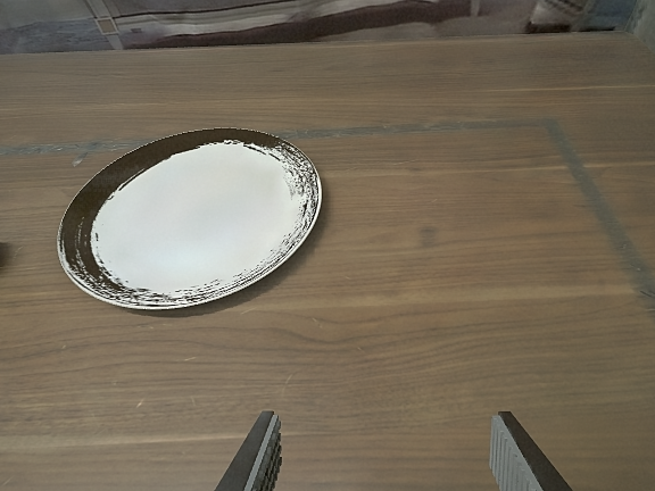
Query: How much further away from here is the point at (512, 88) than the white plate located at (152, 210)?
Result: 5 inches
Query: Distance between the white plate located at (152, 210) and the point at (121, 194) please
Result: 2 inches
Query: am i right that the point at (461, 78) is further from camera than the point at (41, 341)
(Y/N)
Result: Y
